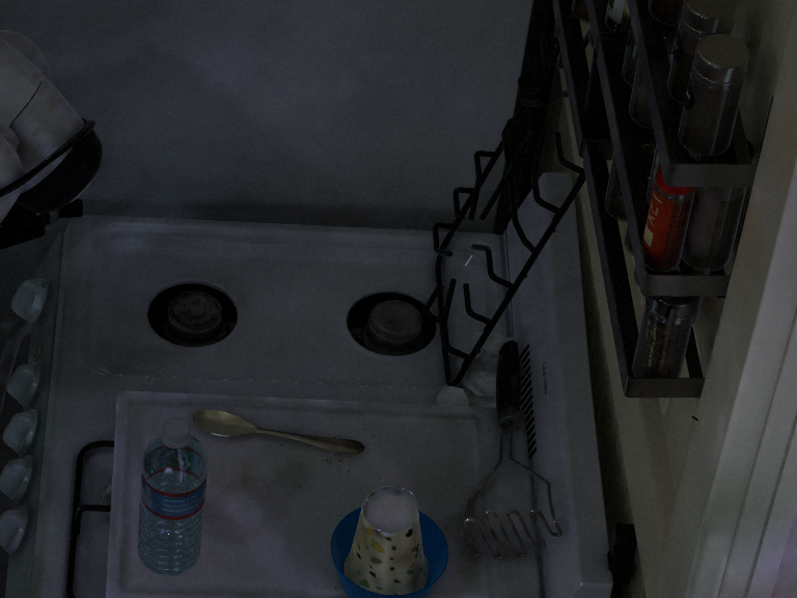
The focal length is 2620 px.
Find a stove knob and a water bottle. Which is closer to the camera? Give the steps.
Stove knob: at (34, 294), depth ≈ 300.9 cm
Water bottle: at (179, 494), depth ≈ 253.8 cm
Depths: 253.8 < 300.9
Closer: water bottle
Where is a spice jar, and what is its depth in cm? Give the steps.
Location: (709, 91)
Edge pixels: (701, 155), (726, 34)
Span in pixels = √((726 - 701)² + (155 - 34)²) = 124 px
True span ≈ 10.2 cm
Depth = focal length · true span / span in pixels = 2620 · 10.2 / 124 = 215.5 cm
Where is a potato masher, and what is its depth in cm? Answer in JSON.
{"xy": [505, 364], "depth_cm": 286.4}
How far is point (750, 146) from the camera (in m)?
2.139
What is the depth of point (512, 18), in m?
2.931
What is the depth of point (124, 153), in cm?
304.0
